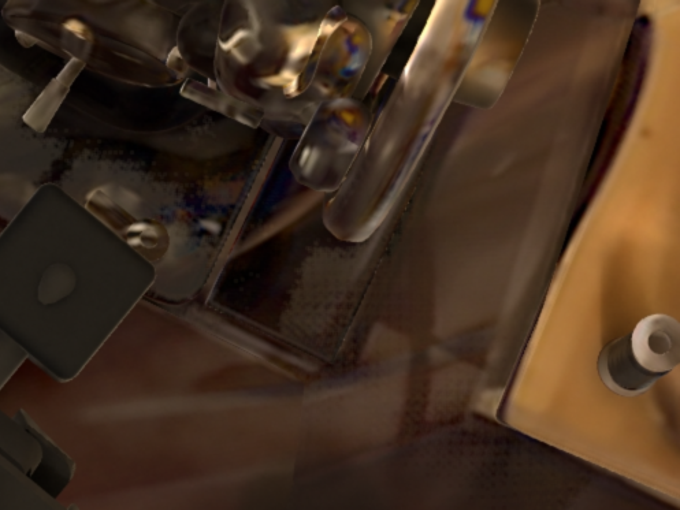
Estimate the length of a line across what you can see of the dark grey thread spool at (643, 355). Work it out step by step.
Physical span ≈ 1.7 cm
Edge pixels: (628, 333), (658, 378)
Span in pixels = sqrt((658 - 628)^2 + (378 - 333)^2) = 54 px
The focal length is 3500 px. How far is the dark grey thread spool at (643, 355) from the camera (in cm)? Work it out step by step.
Depth = focal length * physical span / span in pixels = 3500 * 1.7 / 54 = 110.2 cm
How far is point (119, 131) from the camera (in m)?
1.161
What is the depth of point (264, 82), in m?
0.969
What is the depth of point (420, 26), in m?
0.996
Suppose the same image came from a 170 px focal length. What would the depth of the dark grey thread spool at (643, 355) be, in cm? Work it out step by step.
Depth = focal length * physical span / span in pixels = 170 * 1.7 / 54 = 5.4 cm
